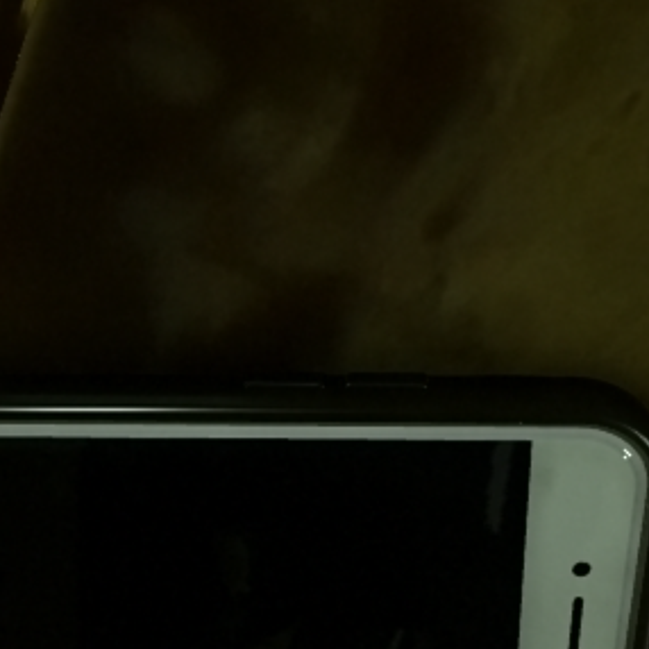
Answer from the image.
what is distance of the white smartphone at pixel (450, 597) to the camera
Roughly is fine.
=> 10 cm.
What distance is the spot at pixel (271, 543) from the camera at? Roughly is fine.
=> 10 cm.
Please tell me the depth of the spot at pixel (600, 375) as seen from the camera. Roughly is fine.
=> 9 cm.
